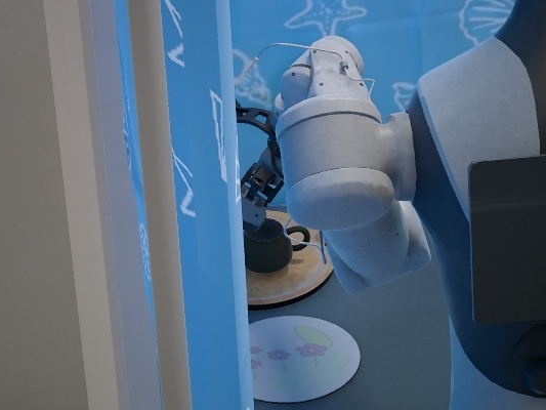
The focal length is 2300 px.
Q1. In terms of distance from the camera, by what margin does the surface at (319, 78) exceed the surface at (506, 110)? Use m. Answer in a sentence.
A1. From the viewpoint, the surface at (319, 78) is farther than the surface at (506, 110) by approximately 0.52 m.

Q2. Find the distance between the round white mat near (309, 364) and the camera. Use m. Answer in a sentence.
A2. The round white mat near (309, 364) sits 3.00 m from the camera.

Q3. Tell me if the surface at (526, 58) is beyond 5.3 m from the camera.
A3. no

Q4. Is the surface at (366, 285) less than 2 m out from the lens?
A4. no

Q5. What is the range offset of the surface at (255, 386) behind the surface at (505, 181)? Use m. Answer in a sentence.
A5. From the camera, the surface at (255, 386) is more distant than the surface at (505, 181) by 0.67 m.

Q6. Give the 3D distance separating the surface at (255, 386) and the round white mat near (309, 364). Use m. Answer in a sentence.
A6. The vector from the surface at (255, 386) to the round white mat near (309, 364) has a length of 0.08 m.

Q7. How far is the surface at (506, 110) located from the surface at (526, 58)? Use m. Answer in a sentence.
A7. Measured in 3D, the distance from the surface at (506, 110) to the surface at (526, 58) is 0.06 m.

